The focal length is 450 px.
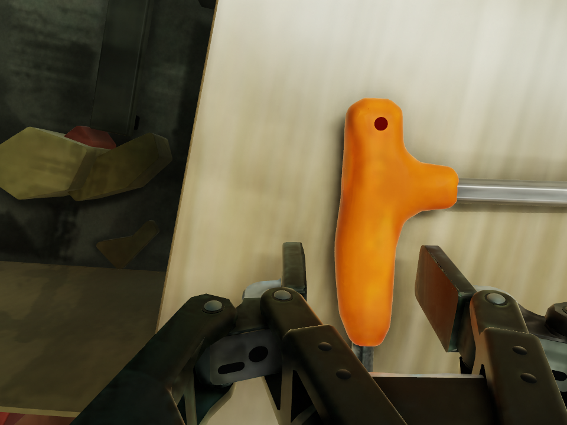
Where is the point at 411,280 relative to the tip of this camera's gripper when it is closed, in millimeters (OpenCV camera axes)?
(26, 9, 20)

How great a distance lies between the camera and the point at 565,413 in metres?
0.079

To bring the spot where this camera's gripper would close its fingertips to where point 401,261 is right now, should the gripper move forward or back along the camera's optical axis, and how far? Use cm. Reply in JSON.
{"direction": "forward", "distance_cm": 1.9}

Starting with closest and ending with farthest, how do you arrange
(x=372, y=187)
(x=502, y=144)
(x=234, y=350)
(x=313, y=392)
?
1. (x=313, y=392)
2. (x=234, y=350)
3. (x=372, y=187)
4. (x=502, y=144)

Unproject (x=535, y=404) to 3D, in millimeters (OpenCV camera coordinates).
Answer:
(45, 35, 80)

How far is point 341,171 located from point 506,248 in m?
0.078

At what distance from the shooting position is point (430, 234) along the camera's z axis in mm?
190

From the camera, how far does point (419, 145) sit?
0.186 m

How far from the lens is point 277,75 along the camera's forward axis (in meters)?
0.184

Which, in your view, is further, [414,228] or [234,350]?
[414,228]

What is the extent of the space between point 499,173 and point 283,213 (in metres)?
0.092

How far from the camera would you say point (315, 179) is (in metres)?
0.188

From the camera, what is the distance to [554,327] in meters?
0.118

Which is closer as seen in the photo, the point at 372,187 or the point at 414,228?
the point at 372,187

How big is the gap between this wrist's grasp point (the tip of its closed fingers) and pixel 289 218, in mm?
36

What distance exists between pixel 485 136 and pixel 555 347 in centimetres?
9.8

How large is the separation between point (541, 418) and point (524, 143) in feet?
0.455

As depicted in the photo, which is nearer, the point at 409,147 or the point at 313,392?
the point at 313,392

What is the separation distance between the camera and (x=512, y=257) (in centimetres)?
19.0

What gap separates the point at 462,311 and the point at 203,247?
10.6 cm

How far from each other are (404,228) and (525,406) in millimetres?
114

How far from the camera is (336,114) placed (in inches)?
7.30

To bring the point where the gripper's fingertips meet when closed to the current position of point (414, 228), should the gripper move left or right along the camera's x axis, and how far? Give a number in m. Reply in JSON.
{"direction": "right", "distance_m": 0.027}

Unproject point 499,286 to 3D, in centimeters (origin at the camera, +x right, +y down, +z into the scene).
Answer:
(9.3, 3.2, 19.1)

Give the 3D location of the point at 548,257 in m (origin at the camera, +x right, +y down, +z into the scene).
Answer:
(0.113, 0.019, 0.190)

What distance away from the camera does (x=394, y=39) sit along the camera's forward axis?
183mm

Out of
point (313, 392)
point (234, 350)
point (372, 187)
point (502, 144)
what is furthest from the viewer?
point (502, 144)
